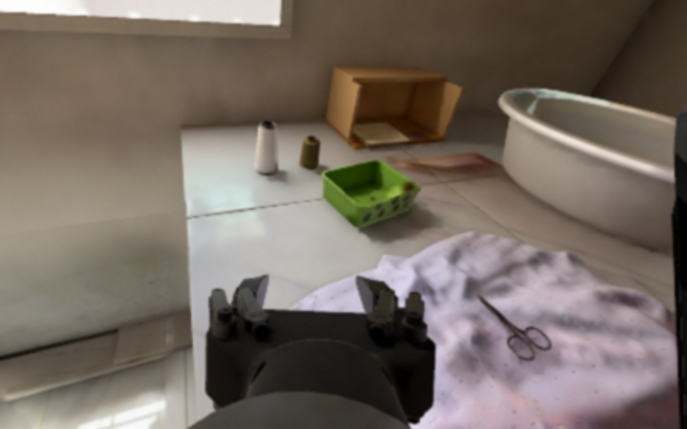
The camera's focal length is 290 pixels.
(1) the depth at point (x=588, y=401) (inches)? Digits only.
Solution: 13.2
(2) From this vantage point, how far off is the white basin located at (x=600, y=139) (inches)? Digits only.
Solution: 36.2
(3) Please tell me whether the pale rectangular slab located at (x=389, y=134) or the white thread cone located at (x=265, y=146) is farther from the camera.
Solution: pale rectangular slab
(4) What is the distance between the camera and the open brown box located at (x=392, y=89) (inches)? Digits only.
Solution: 36.6
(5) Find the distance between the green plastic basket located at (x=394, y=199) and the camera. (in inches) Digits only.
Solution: 20.8
